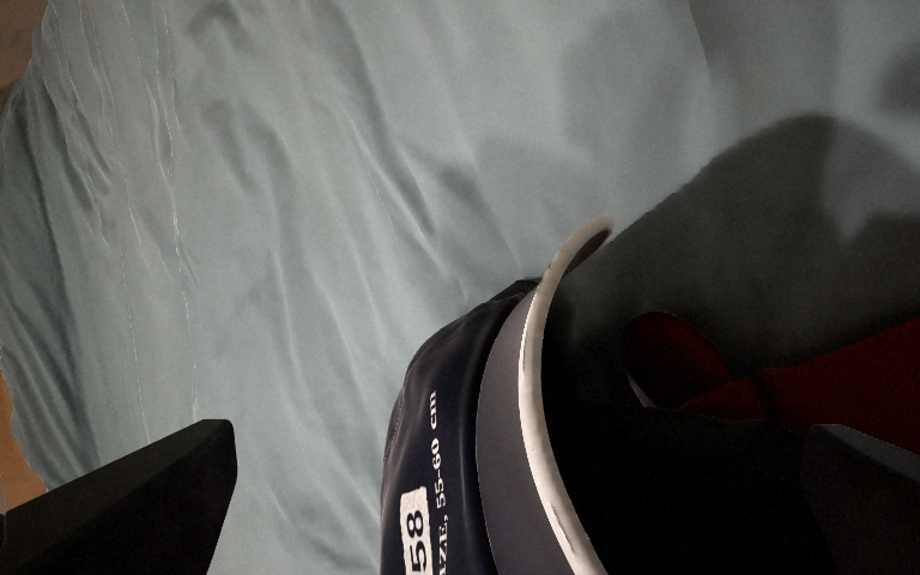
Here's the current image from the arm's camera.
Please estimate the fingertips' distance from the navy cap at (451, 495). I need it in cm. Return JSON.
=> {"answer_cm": 10.4}
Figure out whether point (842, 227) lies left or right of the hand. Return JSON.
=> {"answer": "right"}
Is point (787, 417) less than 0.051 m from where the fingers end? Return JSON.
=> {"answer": false}
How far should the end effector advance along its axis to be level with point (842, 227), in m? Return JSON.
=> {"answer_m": 0.088}
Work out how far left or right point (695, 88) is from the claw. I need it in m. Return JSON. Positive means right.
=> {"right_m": 0.056}
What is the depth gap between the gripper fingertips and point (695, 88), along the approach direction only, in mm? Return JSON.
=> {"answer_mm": 111}
